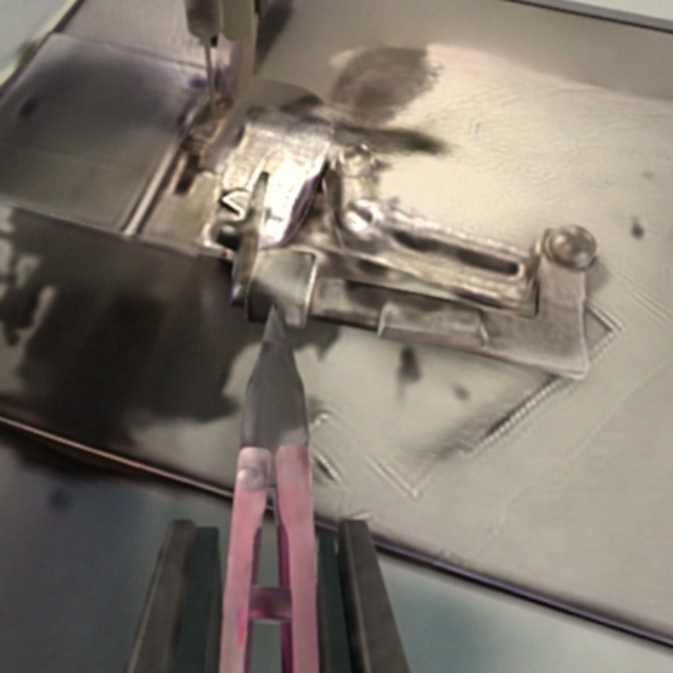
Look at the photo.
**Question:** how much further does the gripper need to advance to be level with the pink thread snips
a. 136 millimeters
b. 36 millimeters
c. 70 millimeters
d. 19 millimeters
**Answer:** d.

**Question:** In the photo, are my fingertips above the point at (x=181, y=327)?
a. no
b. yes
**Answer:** a.

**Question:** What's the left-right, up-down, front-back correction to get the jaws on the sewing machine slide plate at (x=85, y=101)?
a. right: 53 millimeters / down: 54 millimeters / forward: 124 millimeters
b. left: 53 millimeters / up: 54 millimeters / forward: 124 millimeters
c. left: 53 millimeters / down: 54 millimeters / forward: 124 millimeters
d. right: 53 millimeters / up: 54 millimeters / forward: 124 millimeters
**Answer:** b.

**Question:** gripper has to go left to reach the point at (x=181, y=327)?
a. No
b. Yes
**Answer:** b.

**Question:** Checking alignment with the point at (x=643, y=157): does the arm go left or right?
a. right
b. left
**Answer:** a.

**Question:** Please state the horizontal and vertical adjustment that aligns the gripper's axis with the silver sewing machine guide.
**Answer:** Right: 7 millimeters / up: 19 millimeters

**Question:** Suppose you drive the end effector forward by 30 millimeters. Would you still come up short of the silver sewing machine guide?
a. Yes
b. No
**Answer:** a.

